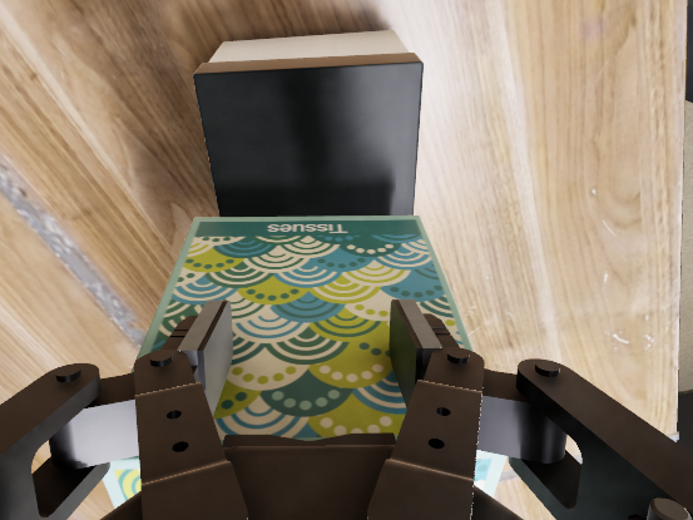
Which lies at a shorter distance from the camera: the spot at (608, 260) or the spot at (72, 162)?
the spot at (72, 162)
Measure the spot at (427, 115) to the spot at (72, 162), straight line.
0.255 m
In this picture, how far from the camera is the spot at (59, 209)?
0.352 m
how much behind the spot at (667, 119) is the spot at (14, 308)
0.058 m
